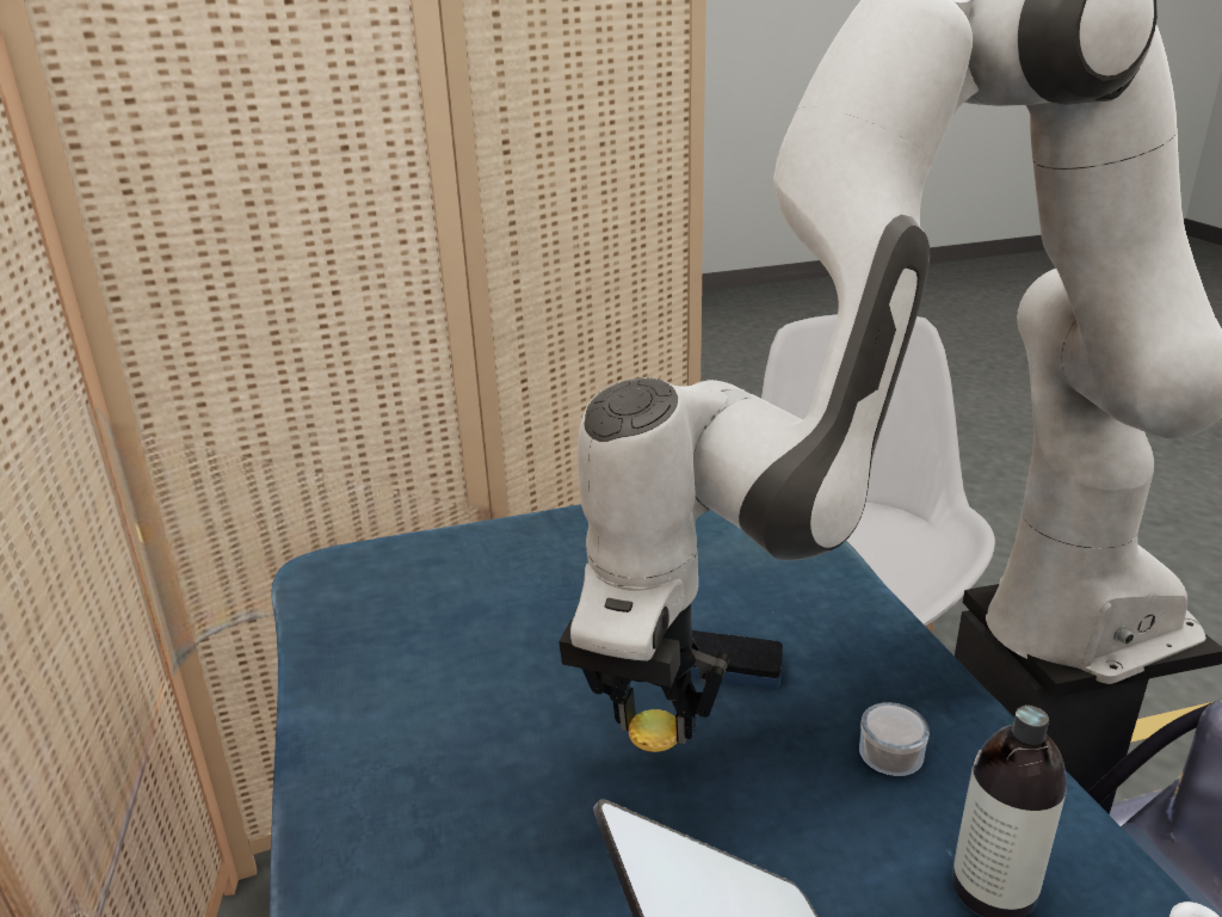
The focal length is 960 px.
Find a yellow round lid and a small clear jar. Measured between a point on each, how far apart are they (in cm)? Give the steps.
Yellow round lid: at (647, 734), depth: about 87.0 cm
Small clear jar: at (886, 761), depth: about 88.7 cm
Difference in the image plane: about 22.3 cm
Depth difference = 88.7 - 87.0 = 1.7 cm
Total distance = sqrt(difference in the image plane^2 + depth difference^2) = sqrt(22.3^2 + 1.7^2) = 22.4 cm
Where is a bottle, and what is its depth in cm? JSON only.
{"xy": [992, 882], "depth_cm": 73.8}
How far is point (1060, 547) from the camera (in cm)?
96.5
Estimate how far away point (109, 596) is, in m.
1.257
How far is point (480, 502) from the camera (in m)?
1.526
